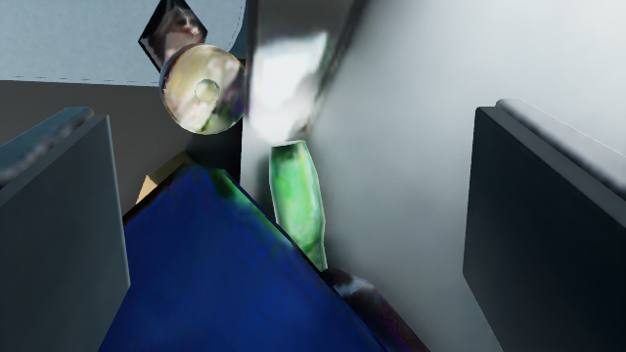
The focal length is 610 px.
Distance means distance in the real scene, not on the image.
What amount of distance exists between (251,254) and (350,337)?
0.02 m

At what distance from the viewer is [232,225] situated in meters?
0.12

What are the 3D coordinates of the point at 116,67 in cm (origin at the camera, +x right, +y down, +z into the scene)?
(-16.5, -9.1, 51.5)

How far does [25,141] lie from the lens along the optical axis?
2.84 inches

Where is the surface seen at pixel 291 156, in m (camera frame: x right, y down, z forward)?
(-0.005, -0.004, 0.132)

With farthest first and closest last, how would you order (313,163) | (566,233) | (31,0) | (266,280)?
(31,0)
(313,163)
(266,280)
(566,233)

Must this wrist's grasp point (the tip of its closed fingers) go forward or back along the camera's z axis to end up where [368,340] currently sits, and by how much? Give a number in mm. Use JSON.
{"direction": "forward", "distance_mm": 21}

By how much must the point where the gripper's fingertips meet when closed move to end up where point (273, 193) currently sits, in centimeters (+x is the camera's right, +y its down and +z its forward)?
(-0.7, 0.0, 4.2)

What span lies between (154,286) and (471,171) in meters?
0.07

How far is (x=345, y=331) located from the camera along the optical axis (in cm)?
11.4

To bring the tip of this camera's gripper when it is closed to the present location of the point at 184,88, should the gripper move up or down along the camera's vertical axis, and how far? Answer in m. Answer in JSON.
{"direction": "up", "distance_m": 0.024}

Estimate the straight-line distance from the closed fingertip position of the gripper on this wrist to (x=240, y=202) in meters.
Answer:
0.03

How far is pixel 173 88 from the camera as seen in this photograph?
0.460 ft

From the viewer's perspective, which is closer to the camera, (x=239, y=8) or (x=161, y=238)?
(x=161, y=238)

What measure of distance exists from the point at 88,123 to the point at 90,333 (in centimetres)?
2.8

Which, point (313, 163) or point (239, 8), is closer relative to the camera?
point (313, 163)

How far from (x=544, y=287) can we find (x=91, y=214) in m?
0.06

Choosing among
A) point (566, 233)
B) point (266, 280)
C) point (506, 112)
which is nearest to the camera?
point (566, 233)

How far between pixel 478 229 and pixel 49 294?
0.190 feet

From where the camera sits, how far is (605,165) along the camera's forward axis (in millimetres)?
61

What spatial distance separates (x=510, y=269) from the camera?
0.252 ft

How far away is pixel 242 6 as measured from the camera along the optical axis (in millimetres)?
509

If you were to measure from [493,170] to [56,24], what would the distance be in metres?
0.50

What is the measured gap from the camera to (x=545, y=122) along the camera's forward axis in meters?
0.08

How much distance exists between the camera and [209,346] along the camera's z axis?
0.12 metres

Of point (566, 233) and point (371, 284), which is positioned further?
point (371, 284)

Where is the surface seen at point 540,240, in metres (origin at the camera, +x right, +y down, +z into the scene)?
(0.025, 0.007, 0.067)
